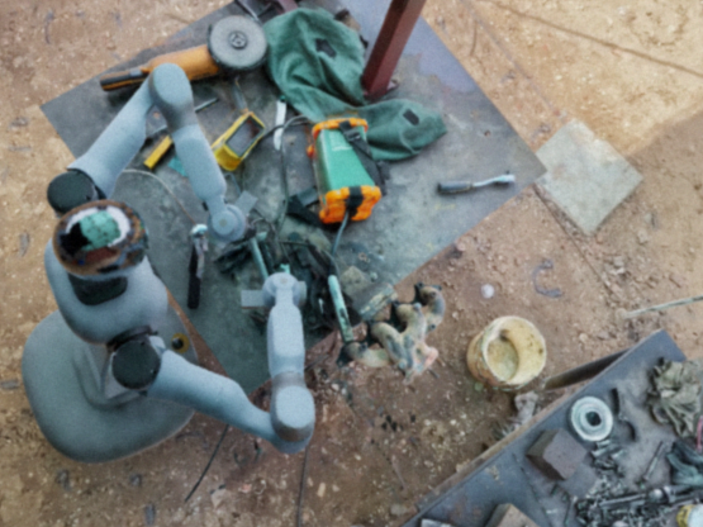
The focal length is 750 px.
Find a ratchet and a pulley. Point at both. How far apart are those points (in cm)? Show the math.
Ratchet: at (455, 184), depth ≈ 230.9 cm
Pulley: at (593, 411), depth ≈ 212.5 cm
Gap across the image ≈ 75.0 cm
Depth gap = 230.9 - 212.5 = 18.4 cm
Distance = √(gap across the image² + depth gap²) = √(75.0² + 18.4²) = 77.2 cm
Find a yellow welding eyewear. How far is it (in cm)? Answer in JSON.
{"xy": [234, 137], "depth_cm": 218.4}
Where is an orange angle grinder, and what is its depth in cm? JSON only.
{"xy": [234, 33], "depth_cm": 224.4}
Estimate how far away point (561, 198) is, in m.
3.24
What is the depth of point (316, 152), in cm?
221.1
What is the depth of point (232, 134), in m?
2.18
